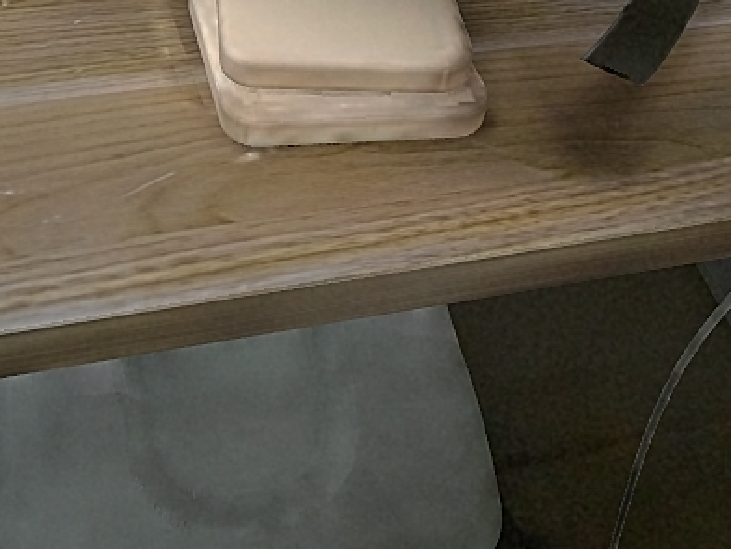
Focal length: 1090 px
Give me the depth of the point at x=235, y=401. 124.8 cm.
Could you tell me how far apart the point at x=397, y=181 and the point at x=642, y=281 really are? 125.0 cm.
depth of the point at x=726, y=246 43.2 cm.
